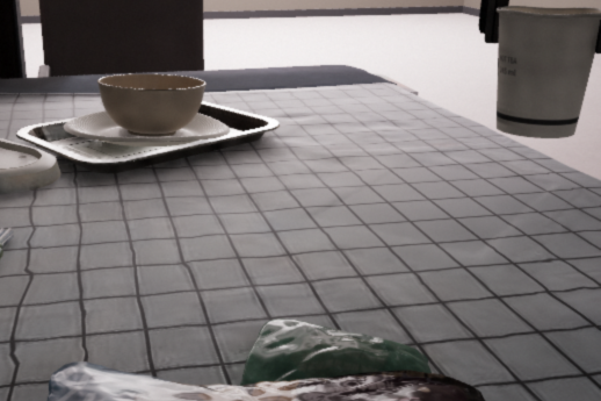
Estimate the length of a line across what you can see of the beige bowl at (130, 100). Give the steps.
Actual span ≈ 10.1 cm
Opposite edges: (104, 105), (200, 105)
Span in pixels = 200 − 104 = 96 px
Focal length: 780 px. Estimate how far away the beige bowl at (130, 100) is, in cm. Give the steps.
Distance = focal length × actual span / span in pixels = 780 × 10.1 / 96 = 82.1 cm
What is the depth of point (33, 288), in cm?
52.0
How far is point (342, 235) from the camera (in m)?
0.608
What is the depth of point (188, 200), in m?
0.685
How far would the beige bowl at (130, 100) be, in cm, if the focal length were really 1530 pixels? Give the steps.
Distance = focal length × actual span / span in pixels = 1530 × 10.1 / 96 = 161.0 cm
